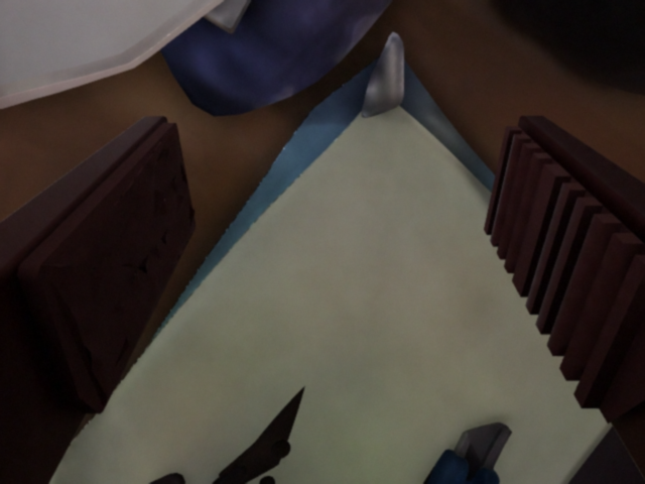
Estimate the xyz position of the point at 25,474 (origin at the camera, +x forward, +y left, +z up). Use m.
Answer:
(0.042, 0.028, -0.022)

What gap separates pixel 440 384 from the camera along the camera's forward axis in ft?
0.634

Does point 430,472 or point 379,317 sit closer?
point 379,317

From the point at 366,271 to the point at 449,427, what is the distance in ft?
0.280

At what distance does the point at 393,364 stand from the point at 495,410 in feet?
0.197

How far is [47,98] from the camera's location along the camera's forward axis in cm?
14.1

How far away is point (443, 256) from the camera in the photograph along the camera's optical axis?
0.180 meters

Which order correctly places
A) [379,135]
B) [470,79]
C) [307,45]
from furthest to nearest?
[470,79] > [379,135] > [307,45]

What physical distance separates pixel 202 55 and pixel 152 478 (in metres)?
0.149

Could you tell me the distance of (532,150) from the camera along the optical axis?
0.066m

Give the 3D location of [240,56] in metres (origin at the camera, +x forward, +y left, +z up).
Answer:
(0.129, 0.024, 0.053)

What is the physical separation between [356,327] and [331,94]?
0.088 meters

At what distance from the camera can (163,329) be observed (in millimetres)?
156

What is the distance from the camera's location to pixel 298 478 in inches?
7.22

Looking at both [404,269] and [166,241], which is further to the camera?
[404,269]

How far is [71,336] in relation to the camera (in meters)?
0.046

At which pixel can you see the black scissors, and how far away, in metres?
[277, 436], 0.176 metres

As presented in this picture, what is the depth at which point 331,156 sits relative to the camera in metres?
0.158
